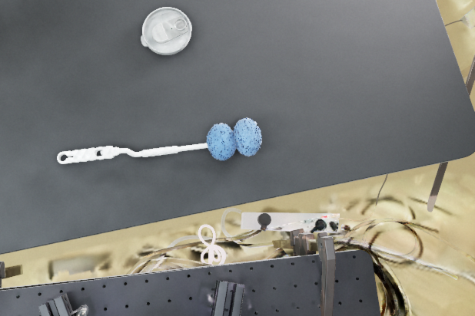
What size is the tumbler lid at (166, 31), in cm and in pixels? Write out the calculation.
True size ≈ 8.9 cm
Opposite edges: (145, 20), (188, 42)
Size in the image = √((188 − 145)² + (42 − 20)²) = 48 px
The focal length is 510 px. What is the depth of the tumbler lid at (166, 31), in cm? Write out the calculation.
Distance = focal length × true size / size in the image = 510 × 8.9 / 48 = 94.6 cm
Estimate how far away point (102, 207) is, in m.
0.837
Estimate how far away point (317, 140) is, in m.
0.883
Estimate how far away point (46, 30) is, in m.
0.903
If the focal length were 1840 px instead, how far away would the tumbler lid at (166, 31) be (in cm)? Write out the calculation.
Distance = focal length × true size / size in the image = 1840 × 8.9 / 48 = 341.2 cm
